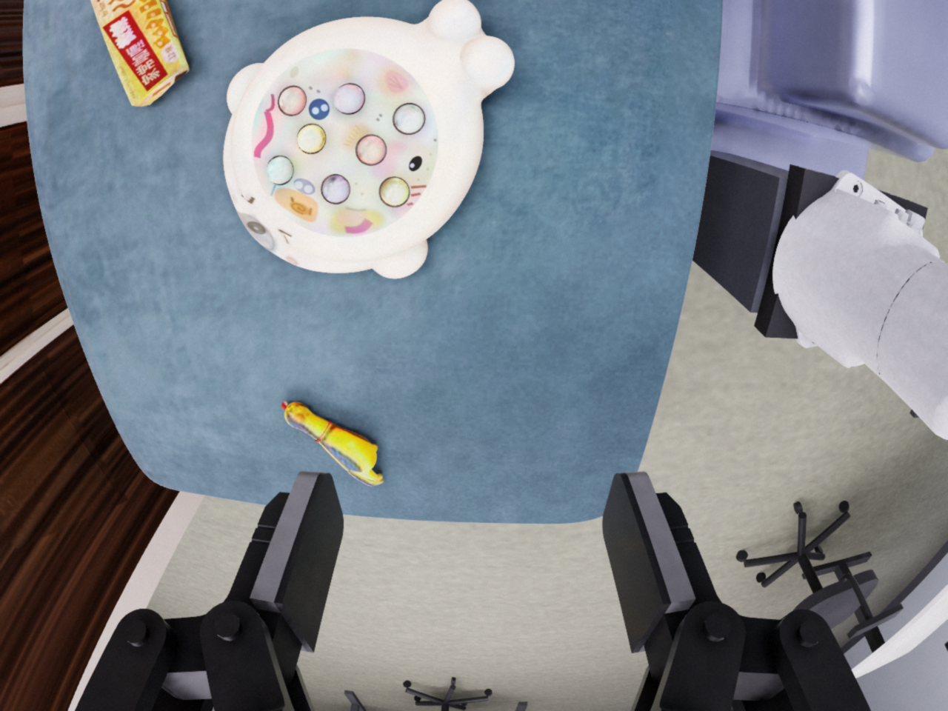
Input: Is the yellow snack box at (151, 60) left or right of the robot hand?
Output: Left!
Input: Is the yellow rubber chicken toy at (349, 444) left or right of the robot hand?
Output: Left!
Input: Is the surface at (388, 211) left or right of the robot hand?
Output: Left!
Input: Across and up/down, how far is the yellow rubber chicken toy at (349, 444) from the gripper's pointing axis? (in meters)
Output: It's 0.13 m left and 0.23 m down.
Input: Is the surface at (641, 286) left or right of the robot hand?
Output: Right!
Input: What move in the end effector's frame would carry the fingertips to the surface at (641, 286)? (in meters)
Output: Move 0.15 m right, 0.06 m down and 0.30 m forward.
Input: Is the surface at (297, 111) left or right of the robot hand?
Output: Left!
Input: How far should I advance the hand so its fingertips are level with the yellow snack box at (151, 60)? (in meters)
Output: Close to 0.28 m.
